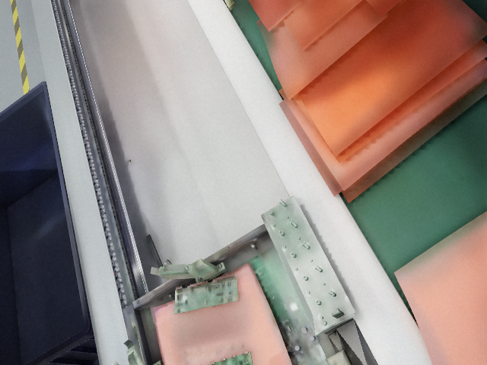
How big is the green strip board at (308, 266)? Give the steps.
Physical span ≈ 16.2 cm
Endpoints: (277, 206), (338, 322)
Span in pixels = sqrt((338 - 277)^2 + (322 - 206)^2) = 131 px
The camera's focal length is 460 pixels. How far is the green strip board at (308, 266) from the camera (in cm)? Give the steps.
Depth = focal length * physical span / span in pixels = 460 * 16.2 / 131 = 56.9 cm
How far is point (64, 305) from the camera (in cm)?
102.3
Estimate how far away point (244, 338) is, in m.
0.566
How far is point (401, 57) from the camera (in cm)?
57.0
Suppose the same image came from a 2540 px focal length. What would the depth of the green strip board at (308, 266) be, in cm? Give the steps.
Depth = focal length * physical span / span in pixels = 2540 * 16.2 / 131 = 314.1 cm
